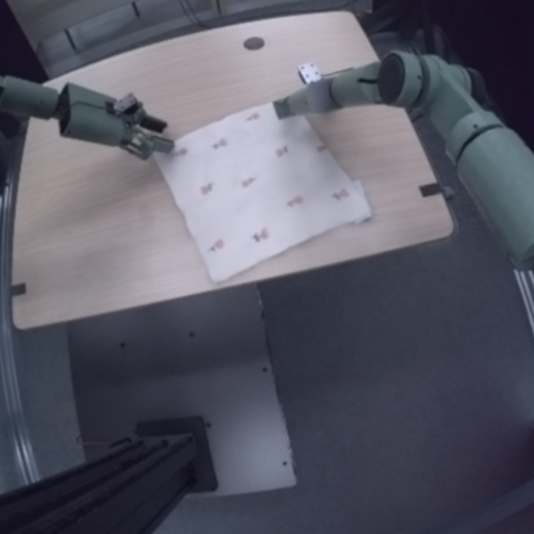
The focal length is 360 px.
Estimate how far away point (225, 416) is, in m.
0.761
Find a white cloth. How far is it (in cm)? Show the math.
Location: (255, 175)
Edge pixels: (184, 216), (330, 153)
Span in the image = √((330 − 184)² + (216 − 153)²) = 159 px
Actual span ≈ 26.7 cm
Distance = focal length × actual span / span in the image = 360 × 26.7 / 159 = 60.5 cm
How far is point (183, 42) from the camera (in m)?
0.700
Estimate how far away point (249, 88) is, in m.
0.652
